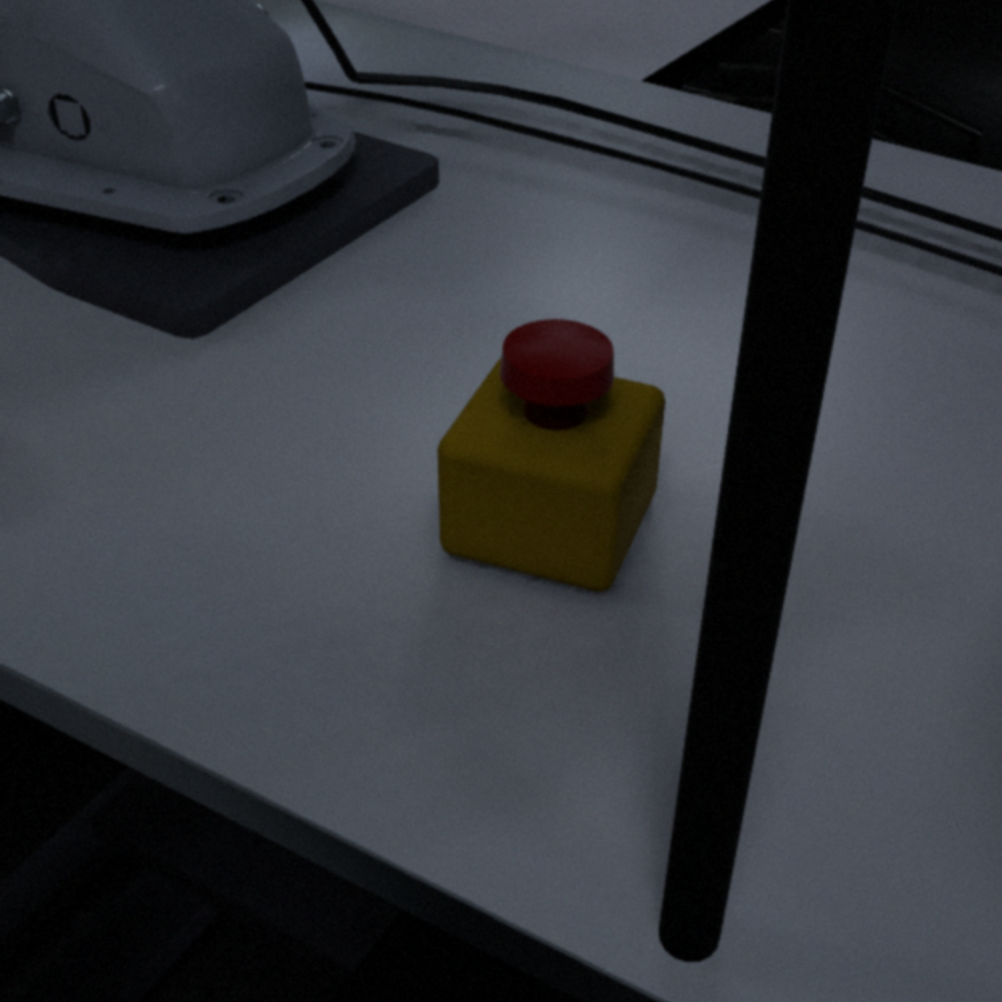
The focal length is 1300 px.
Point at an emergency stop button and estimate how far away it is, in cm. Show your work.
Location: (575, 440)
Edge pixels: (520, 572), (584, 324)
Span in the image = √((584 - 520)² + (572 - 324)²) = 256 px
True span ≈ 9.6 cm
Distance from the camera = focal length · true span / span in the image = 1300 · 9.6 / 256 = 48.8 cm
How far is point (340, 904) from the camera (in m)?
1.07
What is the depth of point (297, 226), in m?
0.67
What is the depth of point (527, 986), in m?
0.92
